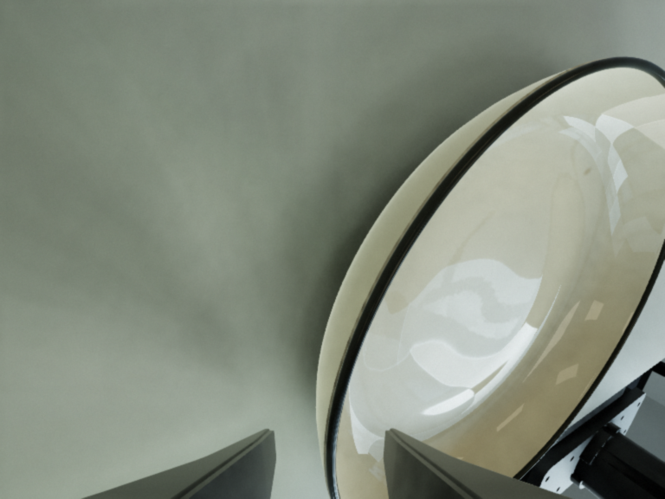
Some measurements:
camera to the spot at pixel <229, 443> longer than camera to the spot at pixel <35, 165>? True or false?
true
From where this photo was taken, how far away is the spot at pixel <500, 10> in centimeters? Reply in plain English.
Looking through the camera, the spot at pixel <500, 10> is about 10.9 cm away.
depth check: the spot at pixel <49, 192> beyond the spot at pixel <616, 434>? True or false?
false
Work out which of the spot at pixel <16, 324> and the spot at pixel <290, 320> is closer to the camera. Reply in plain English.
Of the spot at pixel <16, 324> and the spot at pixel <290, 320>, nearest the camera position is the spot at pixel <16, 324>.
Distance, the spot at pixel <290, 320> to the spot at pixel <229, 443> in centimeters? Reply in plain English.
The vector from the spot at pixel <290, 320> to the spot at pixel <229, 443> has a length of 4.5 cm.
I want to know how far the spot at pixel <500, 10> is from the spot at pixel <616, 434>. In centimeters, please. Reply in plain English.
The spot at pixel <616, 434> lies at a distance from the spot at pixel <500, 10> of about 39.8 cm.
